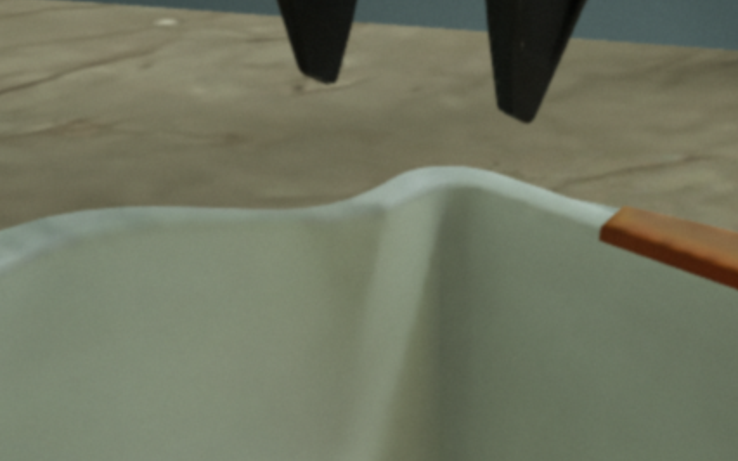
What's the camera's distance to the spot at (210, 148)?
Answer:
roughly 21.5 inches
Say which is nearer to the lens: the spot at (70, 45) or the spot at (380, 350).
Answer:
the spot at (380, 350)
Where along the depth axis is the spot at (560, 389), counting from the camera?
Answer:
roughly 13.7 inches
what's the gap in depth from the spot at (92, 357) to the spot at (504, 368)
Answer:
roughly 4.1 inches
